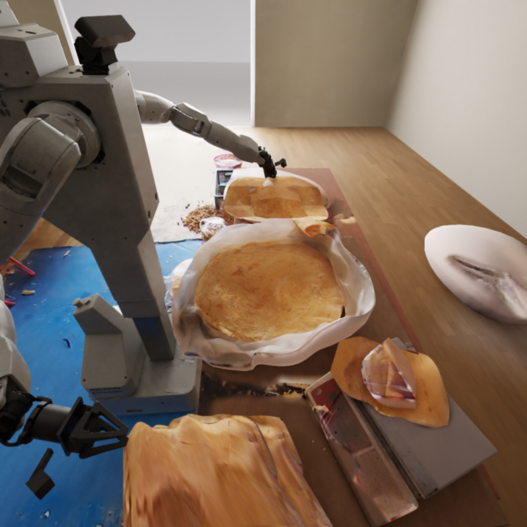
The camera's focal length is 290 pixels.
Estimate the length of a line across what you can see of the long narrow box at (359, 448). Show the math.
True size ≈ 13.0 cm
Edge pixels: (338, 462), (382, 434)
Size in the image = sqrt((382 - 338)^2 + (462 - 434)^2) = 52 px
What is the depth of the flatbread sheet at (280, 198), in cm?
165.7
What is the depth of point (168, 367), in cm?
150.7
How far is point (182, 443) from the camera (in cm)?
61.8
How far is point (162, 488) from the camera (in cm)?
55.8
